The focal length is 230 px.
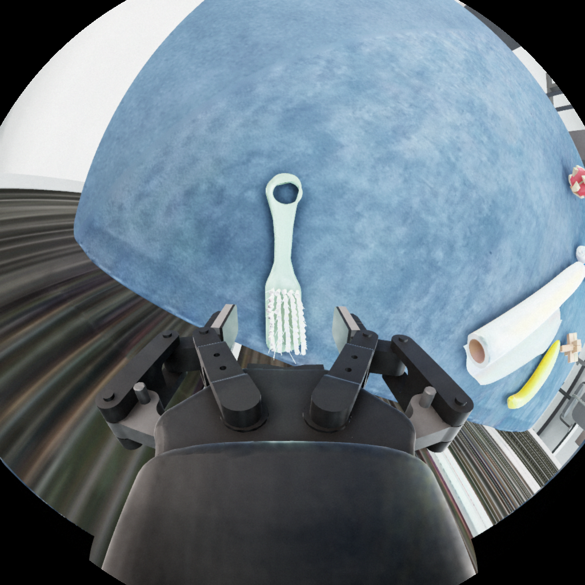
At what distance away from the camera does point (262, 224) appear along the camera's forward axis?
188 mm

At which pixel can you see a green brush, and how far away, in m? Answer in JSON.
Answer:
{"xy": [286, 325], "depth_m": 0.192}

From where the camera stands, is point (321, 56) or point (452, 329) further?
point (452, 329)

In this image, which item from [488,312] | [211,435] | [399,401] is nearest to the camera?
[211,435]

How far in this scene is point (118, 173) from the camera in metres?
0.16

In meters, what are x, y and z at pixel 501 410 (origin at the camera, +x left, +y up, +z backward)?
(-0.441, -0.249, -0.301)

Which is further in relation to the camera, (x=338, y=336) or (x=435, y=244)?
(x=435, y=244)

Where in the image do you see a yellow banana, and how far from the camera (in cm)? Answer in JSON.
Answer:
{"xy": [535, 379], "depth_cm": 26.3}

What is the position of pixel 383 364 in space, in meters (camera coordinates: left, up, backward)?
(-0.046, -0.036, -0.108)

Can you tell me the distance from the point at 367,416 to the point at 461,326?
24.5 cm

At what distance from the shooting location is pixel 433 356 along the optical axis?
23.7 centimetres

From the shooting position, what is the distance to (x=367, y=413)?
6.4 centimetres

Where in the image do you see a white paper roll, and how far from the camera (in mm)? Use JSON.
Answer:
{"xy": [524, 333], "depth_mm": 189}

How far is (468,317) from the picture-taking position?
225 millimetres

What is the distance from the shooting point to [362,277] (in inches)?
8.07

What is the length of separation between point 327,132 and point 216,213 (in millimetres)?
119

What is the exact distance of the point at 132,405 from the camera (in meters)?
0.06

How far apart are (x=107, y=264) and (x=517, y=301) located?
20.66 inches

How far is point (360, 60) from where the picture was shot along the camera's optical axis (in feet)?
0.46

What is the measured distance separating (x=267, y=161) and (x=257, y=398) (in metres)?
0.18
